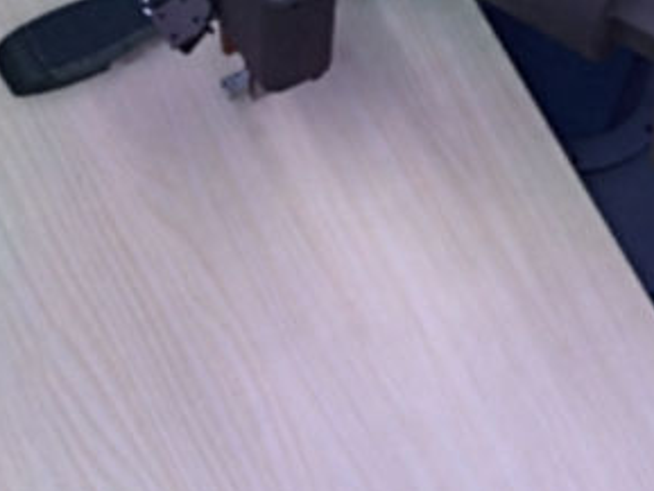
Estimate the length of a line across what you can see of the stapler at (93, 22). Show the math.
True span ≈ 4.7 cm
Edges: (81, 0), (114, 62)
Apparent span = √((114 - 81)² + (62 - 0)²) = 70 px
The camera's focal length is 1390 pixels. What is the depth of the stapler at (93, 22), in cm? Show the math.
Distance = focal length · true span / apparent span = 1390 · 4.7 / 70 = 93.3 cm
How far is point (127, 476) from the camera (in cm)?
82.3
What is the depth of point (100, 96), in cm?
90.5
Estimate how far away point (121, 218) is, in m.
0.88
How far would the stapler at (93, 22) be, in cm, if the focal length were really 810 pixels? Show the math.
Distance = focal length · true span / apparent span = 810 · 4.7 / 70 = 54.4 cm
